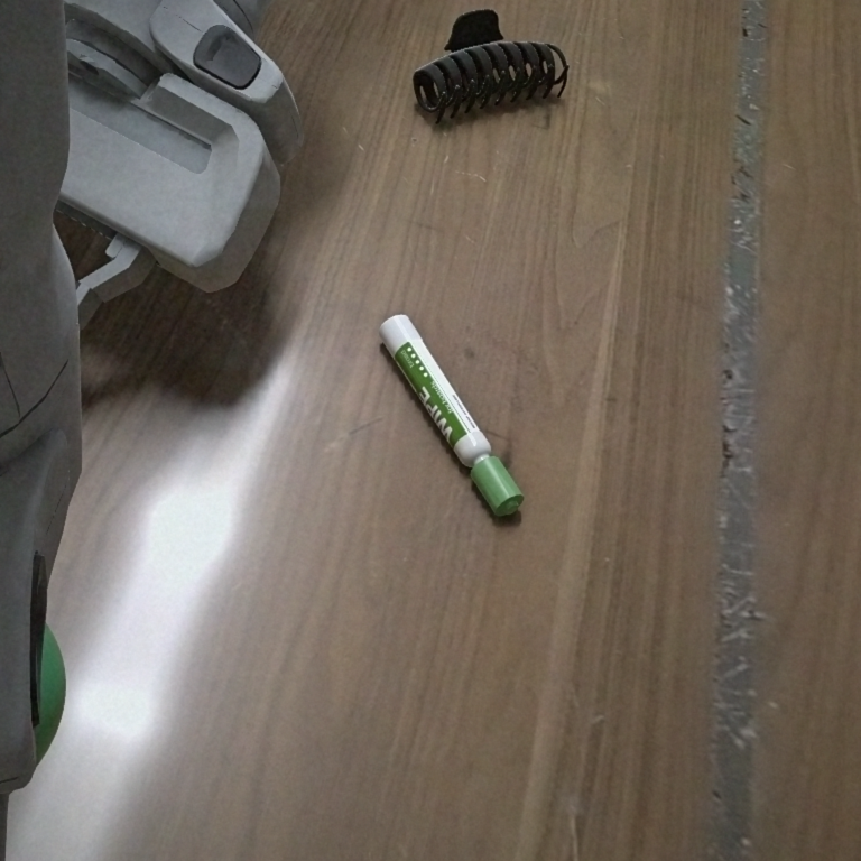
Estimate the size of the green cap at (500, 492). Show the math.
Physical size ≈ 3.0 cm
Edges: (479, 460), (514, 512)
Size in pixels = √((514 − 479)² + (512 − 460)²) = 63 px
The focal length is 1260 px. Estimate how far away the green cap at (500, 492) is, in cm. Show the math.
Depth = focal length × physical size ÷ size in pixels = 1260 × 3.0 ÷ 63 = 60.0 cm
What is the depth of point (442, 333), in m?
0.682
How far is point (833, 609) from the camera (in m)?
0.616
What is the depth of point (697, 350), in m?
0.712
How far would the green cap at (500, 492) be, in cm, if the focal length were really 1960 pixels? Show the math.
Depth = focal length × physical size ÷ size in pixels = 1960 × 3.0 ÷ 63 = 93.3 cm
